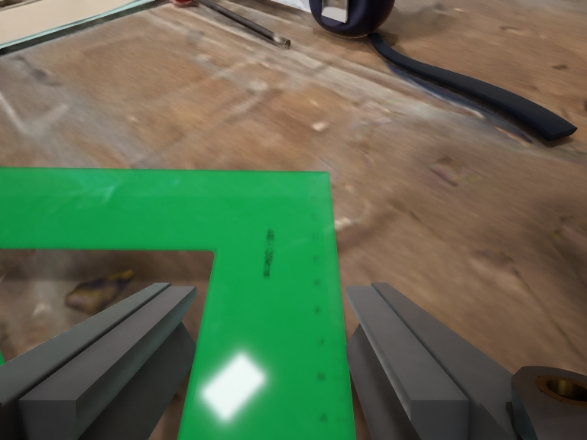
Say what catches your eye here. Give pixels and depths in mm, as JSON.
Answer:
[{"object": "green set square", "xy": [269, 218], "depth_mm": 133}, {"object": "dark blue tape measure", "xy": [530, 112], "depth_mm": 191}, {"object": "red-tipped dark rod", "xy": [231, 16], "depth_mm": 281}]

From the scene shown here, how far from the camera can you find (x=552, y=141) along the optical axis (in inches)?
7.35

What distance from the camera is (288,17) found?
29.9 cm

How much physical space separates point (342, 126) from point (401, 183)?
0.053m

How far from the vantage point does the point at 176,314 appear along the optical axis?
83mm

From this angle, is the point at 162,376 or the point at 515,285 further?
the point at 515,285

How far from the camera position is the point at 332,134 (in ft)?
0.628

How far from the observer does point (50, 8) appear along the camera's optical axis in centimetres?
30.5

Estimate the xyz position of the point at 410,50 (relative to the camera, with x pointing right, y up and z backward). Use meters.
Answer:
(0.089, 0.128, -0.258)

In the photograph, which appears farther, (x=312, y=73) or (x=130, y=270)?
(x=312, y=73)

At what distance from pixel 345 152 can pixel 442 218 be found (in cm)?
6.0

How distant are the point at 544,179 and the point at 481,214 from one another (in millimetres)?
45

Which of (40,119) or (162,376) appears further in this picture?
(40,119)

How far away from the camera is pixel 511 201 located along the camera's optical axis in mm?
159

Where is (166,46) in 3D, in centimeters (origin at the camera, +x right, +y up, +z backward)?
(-9.8, 13.3, -26.3)

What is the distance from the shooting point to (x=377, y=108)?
0.682 ft

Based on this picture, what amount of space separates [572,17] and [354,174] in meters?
0.292

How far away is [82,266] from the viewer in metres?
0.137
